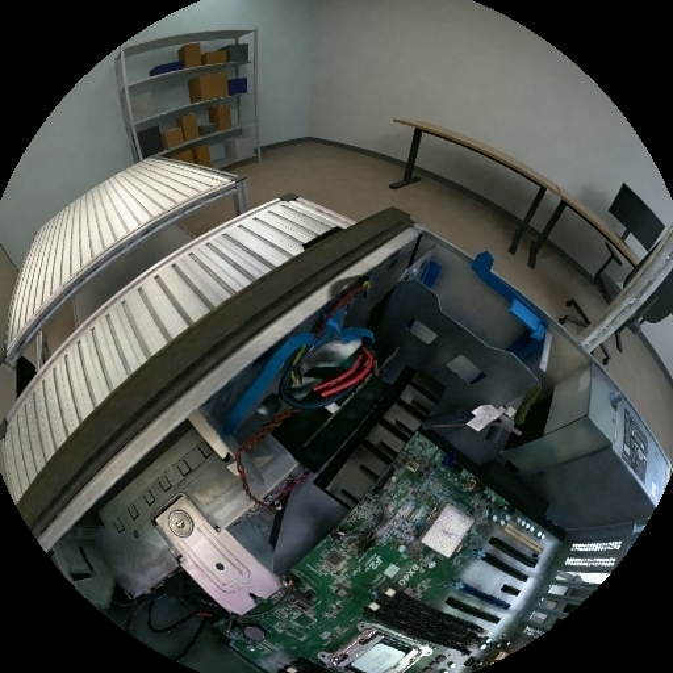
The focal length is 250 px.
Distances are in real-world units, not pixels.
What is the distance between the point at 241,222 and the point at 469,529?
632 mm

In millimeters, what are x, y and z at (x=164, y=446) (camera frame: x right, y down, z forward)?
(-118, 75, 132)

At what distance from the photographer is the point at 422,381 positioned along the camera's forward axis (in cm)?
18.0

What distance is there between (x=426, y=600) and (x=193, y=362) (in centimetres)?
29.4

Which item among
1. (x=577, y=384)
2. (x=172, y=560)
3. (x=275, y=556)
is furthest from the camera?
(x=275, y=556)

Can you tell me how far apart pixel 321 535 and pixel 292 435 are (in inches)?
4.94

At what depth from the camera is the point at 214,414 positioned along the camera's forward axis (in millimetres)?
120

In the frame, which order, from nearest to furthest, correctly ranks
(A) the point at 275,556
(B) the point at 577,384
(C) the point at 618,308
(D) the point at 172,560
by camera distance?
(D) the point at 172,560
(B) the point at 577,384
(A) the point at 275,556
(C) the point at 618,308

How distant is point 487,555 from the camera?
0.498ft

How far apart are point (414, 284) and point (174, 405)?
0.155 meters

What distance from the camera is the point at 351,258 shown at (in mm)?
157

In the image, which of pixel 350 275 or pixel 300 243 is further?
pixel 300 243

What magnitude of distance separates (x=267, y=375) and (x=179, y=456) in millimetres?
97

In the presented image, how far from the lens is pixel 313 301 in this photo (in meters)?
0.133

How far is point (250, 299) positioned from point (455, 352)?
0.142m

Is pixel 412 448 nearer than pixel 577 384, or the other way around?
pixel 577 384

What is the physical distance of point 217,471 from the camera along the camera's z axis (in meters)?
0.135

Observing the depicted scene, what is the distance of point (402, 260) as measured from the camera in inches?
8.17

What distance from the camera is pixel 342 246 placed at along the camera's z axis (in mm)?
159

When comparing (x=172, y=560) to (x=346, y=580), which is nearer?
(x=172, y=560)

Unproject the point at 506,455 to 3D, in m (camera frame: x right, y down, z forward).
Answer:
(0.171, 0.120, 0.191)

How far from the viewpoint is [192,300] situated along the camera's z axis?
13.51 inches

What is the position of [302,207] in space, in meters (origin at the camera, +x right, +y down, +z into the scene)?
(-0.077, -0.297, 0.517)
